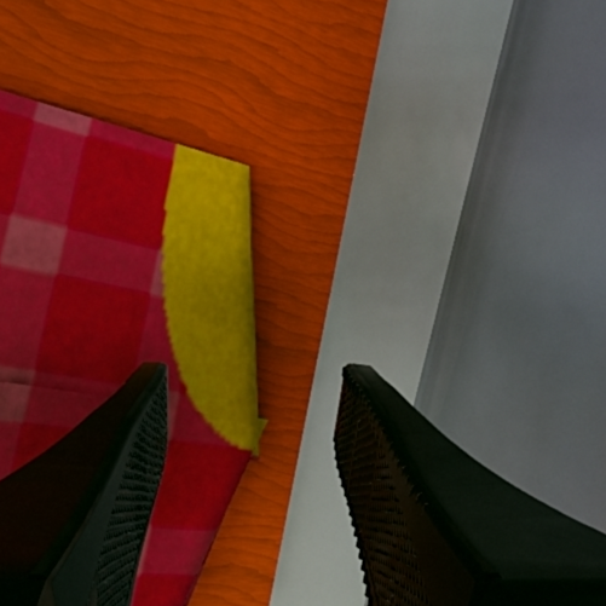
- camera range to the spot at 200,333: 6.0 inches
- more distant: the spot at 149,506 or the spot at 130,74: the spot at 130,74
- camera-to-spot at 5,489 distance: 2.5 inches
- depth at the spot at 299,85: 6.8 inches
- the spot at 397,298 depth value: 11.8 inches
- the spot at 532,107 camera range: 11.5 inches
- dist the spot at 299,85 to the spot at 5,489: 5.9 inches
- distance from the spot at 200,333 to the spot at 532,107: 9.3 inches
